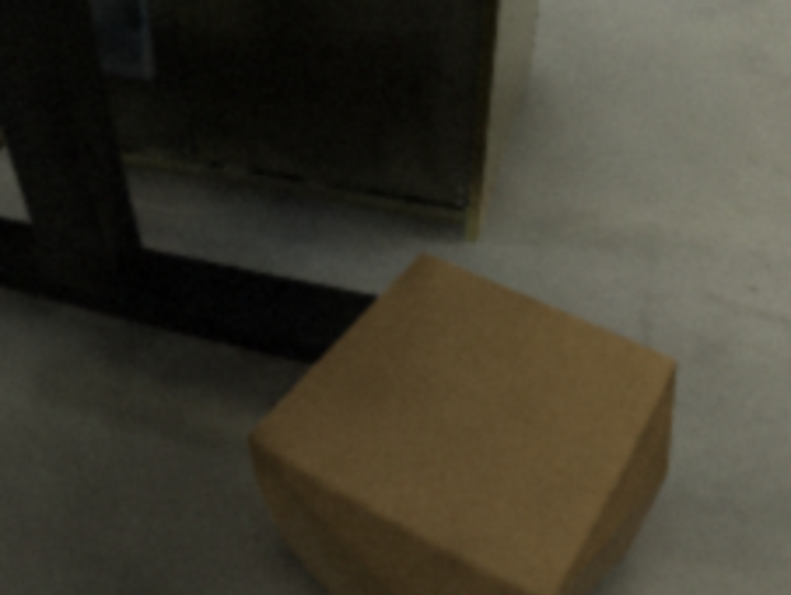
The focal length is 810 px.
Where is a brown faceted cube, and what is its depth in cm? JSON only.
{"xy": [474, 537], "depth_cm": 36.5}
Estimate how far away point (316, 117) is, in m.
0.764
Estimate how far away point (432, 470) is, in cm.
39.3
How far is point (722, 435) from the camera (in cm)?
62.5
